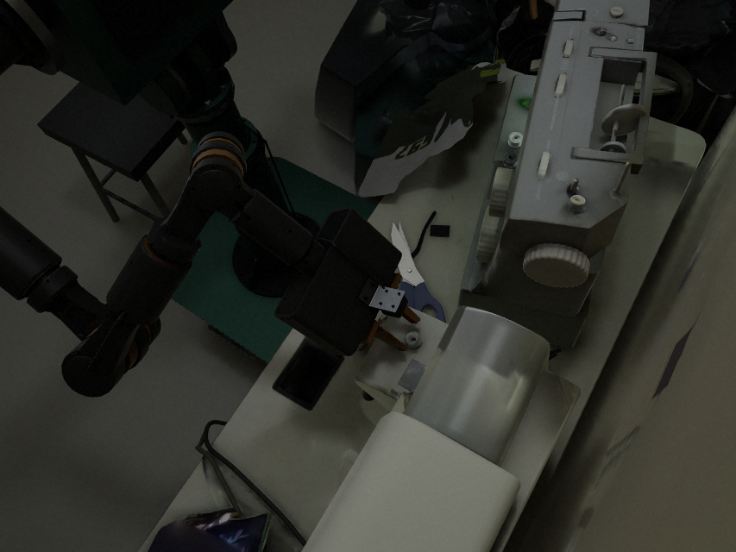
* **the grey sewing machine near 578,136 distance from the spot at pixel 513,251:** 138 mm.
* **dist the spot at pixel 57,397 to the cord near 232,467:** 1167 mm.
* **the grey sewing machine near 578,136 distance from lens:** 642 mm.
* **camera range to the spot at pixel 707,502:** 255 mm.
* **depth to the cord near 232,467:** 794 mm.
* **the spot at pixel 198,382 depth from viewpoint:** 1690 mm.
